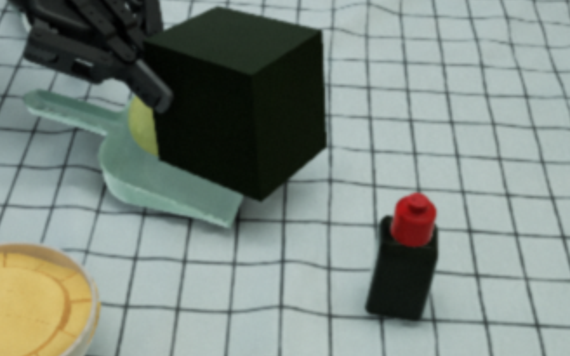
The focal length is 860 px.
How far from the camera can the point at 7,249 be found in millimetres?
585

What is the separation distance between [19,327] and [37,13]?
22.9 centimetres

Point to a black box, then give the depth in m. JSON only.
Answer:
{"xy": [242, 94], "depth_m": 0.594}

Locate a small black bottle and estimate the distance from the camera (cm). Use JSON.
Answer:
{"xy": [400, 299], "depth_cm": 60.0}

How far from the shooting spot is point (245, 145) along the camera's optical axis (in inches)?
24.24

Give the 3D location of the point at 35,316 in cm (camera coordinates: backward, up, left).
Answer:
(-54.2, -8.8, 15.7)

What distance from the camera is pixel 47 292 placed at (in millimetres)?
557

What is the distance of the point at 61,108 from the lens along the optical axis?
29.08 inches

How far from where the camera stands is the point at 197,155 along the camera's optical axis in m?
0.654

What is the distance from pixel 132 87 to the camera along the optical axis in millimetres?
641

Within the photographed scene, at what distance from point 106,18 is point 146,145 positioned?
0.363 feet

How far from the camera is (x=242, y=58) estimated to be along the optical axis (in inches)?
23.77

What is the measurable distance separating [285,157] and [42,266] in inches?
7.53

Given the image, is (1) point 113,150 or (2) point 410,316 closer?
(2) point 410,316

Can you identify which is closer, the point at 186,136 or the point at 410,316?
the point at 410,316

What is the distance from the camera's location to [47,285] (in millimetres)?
562

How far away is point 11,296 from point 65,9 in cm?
21.3

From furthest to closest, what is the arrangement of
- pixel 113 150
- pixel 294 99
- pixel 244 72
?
pixel 113 150 → pixel 294 99 → pixel 244 72

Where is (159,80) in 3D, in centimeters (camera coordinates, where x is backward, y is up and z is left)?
(-63.6, 7.1, 9.2)
